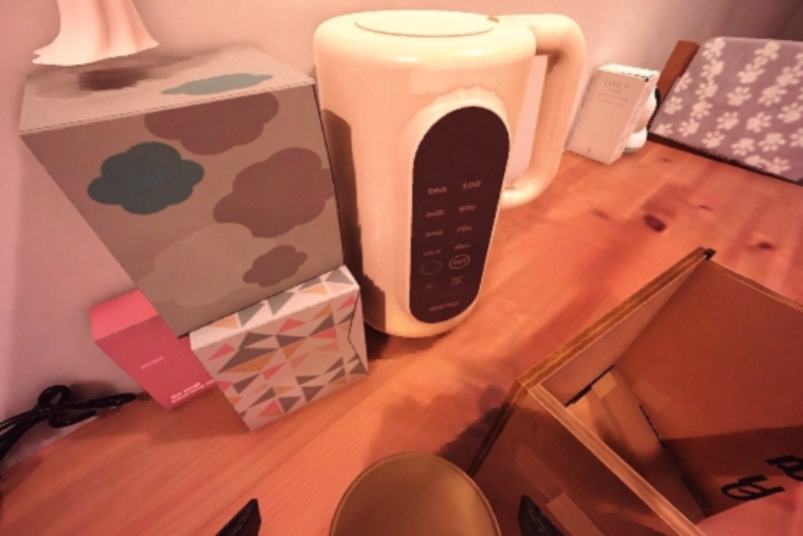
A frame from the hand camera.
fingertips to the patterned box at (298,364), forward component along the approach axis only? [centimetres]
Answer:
14.5 cm.
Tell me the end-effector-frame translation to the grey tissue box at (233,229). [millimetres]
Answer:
Left 90 mm, up 78 mm, forward 104 mm.
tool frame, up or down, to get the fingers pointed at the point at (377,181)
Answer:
Up.
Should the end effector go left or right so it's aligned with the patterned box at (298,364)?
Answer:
Left.
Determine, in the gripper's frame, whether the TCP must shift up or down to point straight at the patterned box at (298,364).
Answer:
Down.
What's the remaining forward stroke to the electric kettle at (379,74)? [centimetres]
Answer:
12.2 cm.
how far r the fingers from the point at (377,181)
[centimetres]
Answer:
18.3 cm.
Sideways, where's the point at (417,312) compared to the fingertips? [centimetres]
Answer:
Right 1.8 cm.
